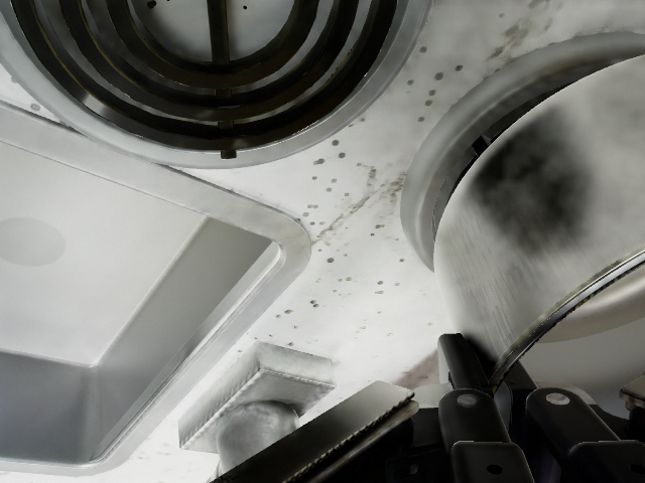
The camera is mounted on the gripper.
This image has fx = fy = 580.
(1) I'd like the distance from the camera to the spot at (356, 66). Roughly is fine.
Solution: 7 inches
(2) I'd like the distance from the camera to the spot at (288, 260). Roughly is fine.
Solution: 10 inches
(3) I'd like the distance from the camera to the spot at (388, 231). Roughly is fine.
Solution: 10 inches
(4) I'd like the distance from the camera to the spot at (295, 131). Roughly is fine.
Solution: 8 inches
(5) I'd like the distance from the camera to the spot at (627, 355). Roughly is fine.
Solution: 9 inches
